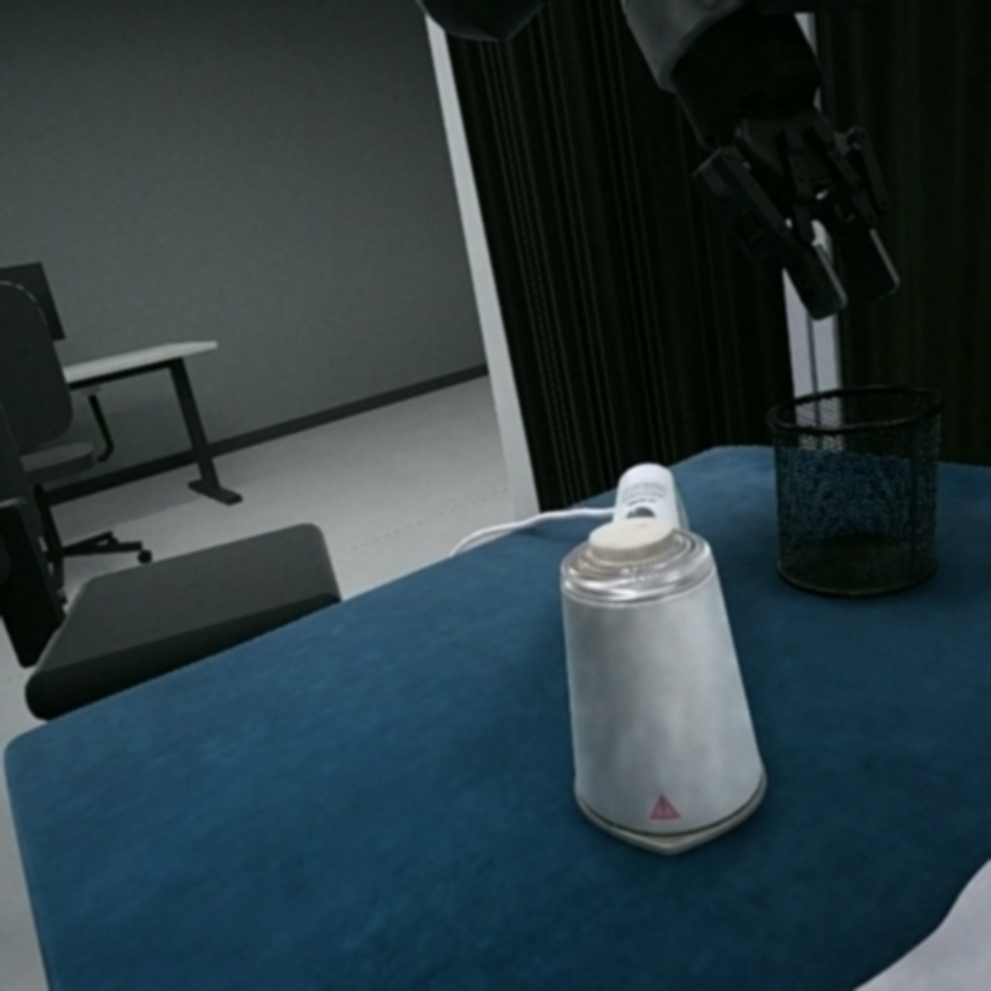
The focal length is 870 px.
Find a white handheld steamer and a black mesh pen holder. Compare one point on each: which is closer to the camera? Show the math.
White handheld steamer: pixel (649, 723), depth: about 30.3 cm
Black mesh pen holder: pixel (901, 575), depth: about 45.4 cm
Compare the depths: 30.3 < 45.4
Closer to the camera: white handheld steamer
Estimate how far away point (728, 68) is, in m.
0.48
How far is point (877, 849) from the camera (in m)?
0.29
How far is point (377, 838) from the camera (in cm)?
34.7
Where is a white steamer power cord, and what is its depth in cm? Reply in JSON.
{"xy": [531, 521], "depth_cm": 65.4}
